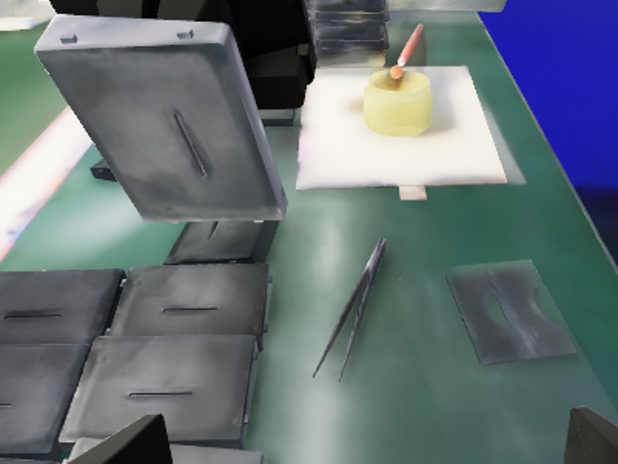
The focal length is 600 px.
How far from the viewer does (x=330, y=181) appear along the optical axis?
17.59 inches

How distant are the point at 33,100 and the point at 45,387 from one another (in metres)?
0.391

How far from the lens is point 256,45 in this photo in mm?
291

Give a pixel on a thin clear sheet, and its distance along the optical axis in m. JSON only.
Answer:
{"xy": [476, 379], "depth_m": 0.282}

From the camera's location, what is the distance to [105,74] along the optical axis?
0.181 m

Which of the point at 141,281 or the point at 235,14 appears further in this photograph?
the point at 141,281

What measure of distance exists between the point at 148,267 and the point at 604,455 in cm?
29.4

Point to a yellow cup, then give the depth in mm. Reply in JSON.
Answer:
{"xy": [401, 117], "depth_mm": 488}

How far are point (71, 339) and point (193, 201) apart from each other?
13.8cm

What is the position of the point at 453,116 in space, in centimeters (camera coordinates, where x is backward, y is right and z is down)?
(-53.0, 13.2, -10.5)

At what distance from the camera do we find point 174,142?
0.200 metres

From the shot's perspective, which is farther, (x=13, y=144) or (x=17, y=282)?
(x=13, y=144)

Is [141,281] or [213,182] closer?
[213,182]

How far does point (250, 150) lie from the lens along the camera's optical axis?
19.8cm

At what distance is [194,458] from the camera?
0.805ft

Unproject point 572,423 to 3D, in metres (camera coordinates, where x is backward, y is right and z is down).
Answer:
(-0.104, 0.048, 0.035)

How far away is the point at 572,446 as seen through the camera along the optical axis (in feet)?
0.340

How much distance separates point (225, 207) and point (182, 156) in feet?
0.090

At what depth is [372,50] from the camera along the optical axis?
24.43 inches
